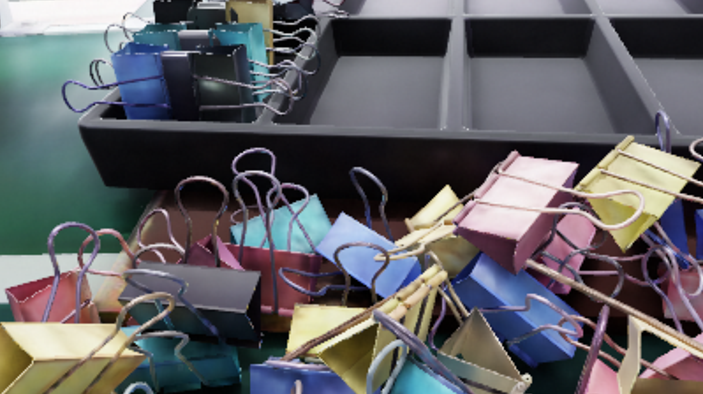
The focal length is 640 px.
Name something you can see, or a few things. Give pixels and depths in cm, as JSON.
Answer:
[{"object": "blue clip", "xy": [342, 226], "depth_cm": 31.8}, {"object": "yellow clip", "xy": [651, 171], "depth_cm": 27.3}]

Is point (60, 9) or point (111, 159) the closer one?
point (111, 159)

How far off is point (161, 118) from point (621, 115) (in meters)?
0.298

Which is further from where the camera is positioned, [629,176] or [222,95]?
[222,95]

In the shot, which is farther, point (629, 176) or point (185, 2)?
point (185, 2)

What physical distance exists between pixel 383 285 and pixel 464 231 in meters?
0.044

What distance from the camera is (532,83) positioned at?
1.603ft

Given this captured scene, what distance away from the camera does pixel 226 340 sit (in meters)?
0.268

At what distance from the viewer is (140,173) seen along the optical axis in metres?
0.403

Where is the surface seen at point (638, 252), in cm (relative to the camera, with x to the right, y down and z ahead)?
(14.8, 2.8, 33.7)

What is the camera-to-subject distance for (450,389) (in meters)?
0.208

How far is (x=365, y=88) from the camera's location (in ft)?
1.624

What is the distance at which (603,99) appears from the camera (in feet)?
1.493

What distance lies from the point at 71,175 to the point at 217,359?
0.868 feet

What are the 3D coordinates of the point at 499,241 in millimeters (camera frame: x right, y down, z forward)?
(63, 19, 278)

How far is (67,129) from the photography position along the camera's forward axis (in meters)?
0.533

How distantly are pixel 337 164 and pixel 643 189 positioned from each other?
0.555ft

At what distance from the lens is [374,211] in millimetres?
379
